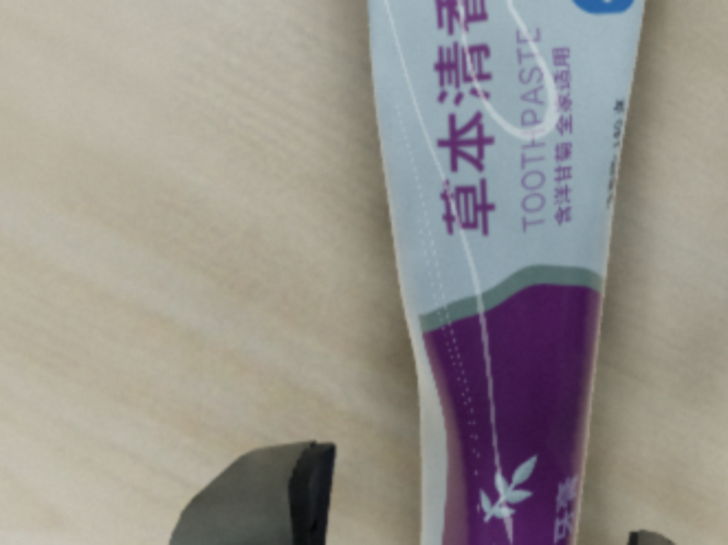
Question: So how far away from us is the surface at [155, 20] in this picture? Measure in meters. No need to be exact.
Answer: 0.18 meters

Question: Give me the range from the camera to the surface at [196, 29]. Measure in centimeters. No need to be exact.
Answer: 18 centimeters

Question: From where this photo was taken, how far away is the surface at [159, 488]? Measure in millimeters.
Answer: 223 millimeters

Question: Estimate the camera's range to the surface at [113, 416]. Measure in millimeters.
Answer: 216 millimeters

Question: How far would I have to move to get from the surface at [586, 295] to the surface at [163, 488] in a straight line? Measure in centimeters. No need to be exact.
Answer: 9 centimeters

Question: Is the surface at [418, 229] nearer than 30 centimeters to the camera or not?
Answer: yes

